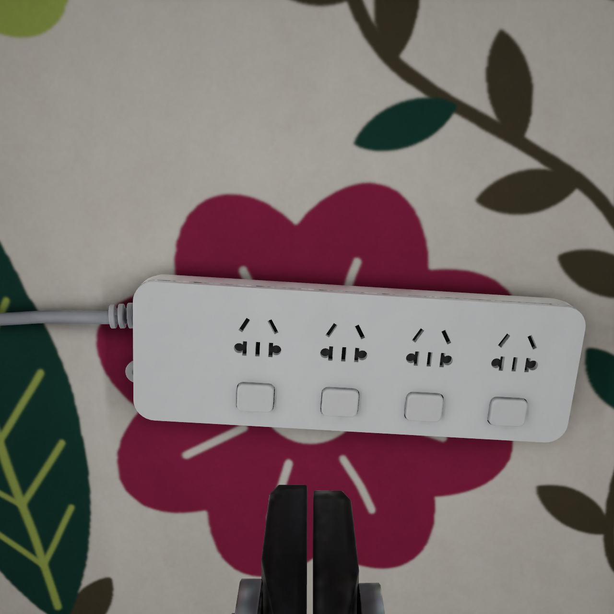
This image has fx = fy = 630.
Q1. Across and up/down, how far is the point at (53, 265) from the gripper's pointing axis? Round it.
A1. 13 cm left and 5 cm up

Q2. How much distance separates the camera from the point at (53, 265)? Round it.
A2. 32 cm

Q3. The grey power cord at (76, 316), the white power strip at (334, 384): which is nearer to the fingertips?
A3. the white power strip

